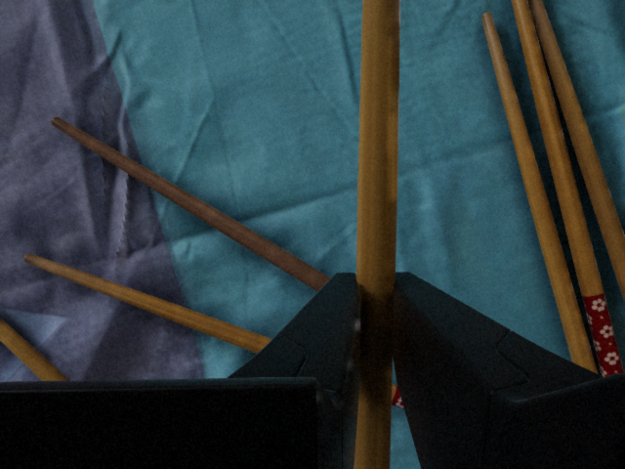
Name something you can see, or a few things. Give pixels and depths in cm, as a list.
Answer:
- plain brown chopstick (147, 176): 21.5 cm
- wooden chopstick (558, 148): 21.5 cm

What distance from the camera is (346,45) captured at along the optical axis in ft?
0.72

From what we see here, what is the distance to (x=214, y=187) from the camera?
223 millimetres

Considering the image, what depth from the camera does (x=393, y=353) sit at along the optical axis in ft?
0.35

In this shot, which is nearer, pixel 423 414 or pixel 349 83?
pixel 423 414

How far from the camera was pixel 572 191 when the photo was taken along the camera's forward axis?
21.5 centimetres

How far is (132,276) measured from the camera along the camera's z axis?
223 mm

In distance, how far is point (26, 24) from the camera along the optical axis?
0.22 metres

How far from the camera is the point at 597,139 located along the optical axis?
0.22 m

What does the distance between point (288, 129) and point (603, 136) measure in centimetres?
12.5

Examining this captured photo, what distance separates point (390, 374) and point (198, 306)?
0.13 metres

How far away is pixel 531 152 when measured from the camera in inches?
8.49

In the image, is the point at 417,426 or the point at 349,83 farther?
the point at 349,83

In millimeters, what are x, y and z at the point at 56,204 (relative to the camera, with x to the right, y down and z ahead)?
(-102, -12, 223)

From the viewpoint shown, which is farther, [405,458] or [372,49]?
[405,458]

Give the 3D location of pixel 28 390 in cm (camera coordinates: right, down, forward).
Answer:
(-1.9, 1.1, 3.8)

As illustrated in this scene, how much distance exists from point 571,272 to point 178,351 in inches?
6.36

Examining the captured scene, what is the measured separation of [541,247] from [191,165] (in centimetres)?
14.2
